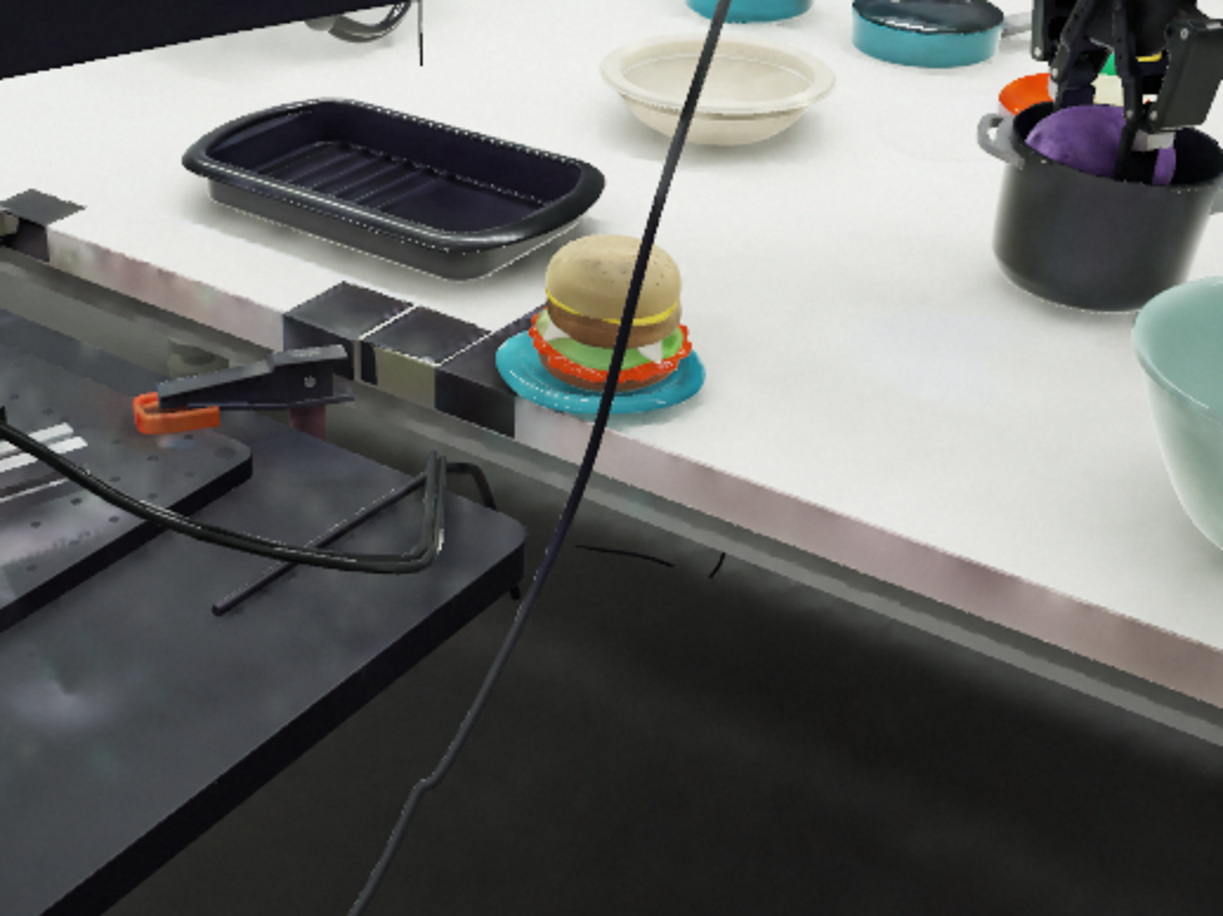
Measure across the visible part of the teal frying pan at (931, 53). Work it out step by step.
Actual size ~ 10.8 cm
Opposite edges: (850, 36), (998, 40)
Size in the image = sqrt((998 - 850)**2 + (40 - 36)**2) = 148 px
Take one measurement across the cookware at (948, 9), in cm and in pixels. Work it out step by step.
Actual size ~ 10.9 cm
Opposite edges: (854, 9), (1000, 9)
Size in the image = 1000 - 854 = 146 px
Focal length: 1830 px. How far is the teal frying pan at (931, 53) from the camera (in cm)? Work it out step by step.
Depth = focal length * actual size / size in the image = 1830 * 10.8 / 148 = 133.5 cm
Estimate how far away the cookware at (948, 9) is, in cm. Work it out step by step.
Depth = focal length * actual size / size in the image = 1830 * 10.9 / 146 = 136.6 cm
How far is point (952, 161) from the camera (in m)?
1.193
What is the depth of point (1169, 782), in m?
1.806
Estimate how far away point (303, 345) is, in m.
0.984
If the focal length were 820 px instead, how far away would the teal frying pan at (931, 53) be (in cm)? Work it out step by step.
Depth = focal length * actual size / size in the image = 820 * 10.8 / 148 = 59.8 cm
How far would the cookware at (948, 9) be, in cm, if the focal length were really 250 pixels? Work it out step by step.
Depth = focal length * actual size / size in the image = 250 * 10.9 / 146 = 18.7 cm
